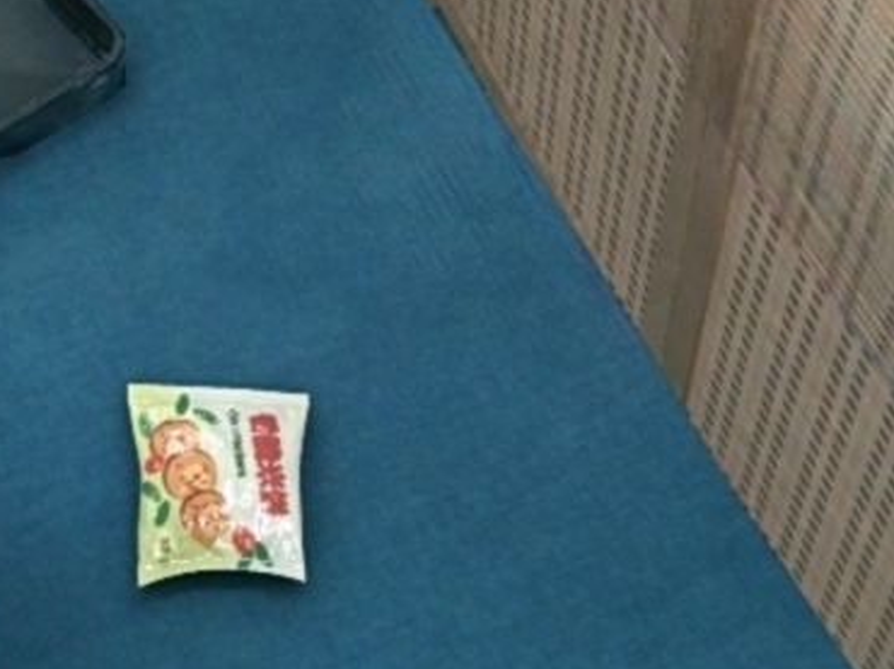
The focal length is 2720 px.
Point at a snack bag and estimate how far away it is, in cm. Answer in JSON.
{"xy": [206, 522], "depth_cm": 131.9}
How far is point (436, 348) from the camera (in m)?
1.405
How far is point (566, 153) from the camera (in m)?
2.232
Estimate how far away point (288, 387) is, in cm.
139.4
